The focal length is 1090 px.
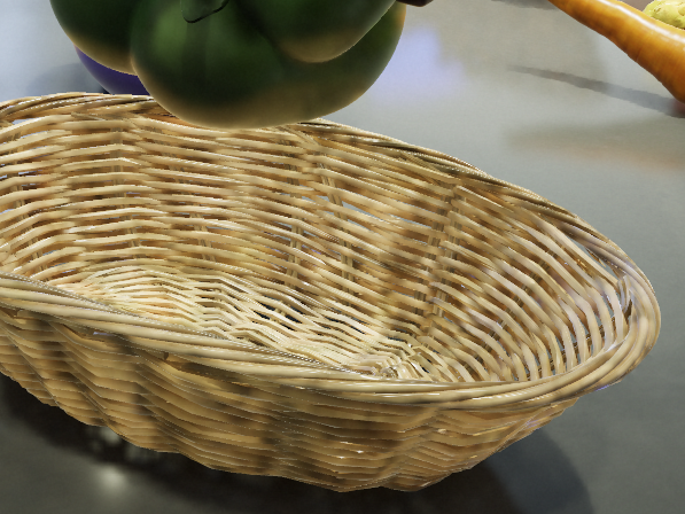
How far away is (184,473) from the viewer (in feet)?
0.973

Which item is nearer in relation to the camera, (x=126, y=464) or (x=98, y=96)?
(x=126, y=464)

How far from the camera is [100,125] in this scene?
0.378m

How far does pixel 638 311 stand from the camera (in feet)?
0.938

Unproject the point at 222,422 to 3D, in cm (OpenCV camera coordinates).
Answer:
(-2.9, 4.0, 26.3)

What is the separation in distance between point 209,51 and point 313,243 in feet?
0.531

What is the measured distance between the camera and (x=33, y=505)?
0.910 feet

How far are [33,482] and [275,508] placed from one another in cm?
6.4

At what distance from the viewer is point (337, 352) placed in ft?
1.160

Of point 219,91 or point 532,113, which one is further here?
point 532,113

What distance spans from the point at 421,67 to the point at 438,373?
1.224ft

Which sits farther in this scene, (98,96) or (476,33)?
(476,33)

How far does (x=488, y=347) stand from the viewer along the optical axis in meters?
0.340

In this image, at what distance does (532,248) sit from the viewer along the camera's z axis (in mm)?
340

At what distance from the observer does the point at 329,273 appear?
0.378 m

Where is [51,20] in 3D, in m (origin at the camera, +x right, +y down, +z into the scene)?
(-0.180, -0.146, 0.672)
